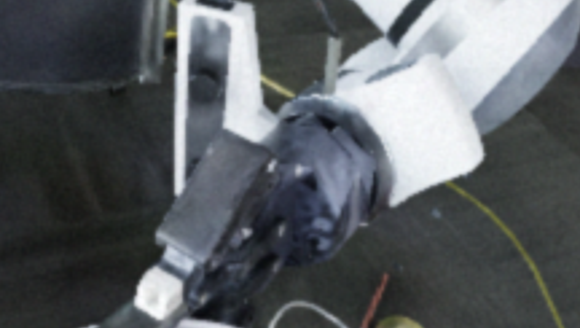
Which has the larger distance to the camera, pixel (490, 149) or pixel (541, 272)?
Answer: pixel (490, 149)
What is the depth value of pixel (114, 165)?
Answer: 150 cm
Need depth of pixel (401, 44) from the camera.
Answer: 39 cm
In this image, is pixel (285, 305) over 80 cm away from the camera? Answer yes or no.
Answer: yes
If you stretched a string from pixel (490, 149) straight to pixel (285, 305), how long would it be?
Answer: 91 cm
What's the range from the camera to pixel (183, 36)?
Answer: 36 cm
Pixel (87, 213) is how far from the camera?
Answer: 137 cm
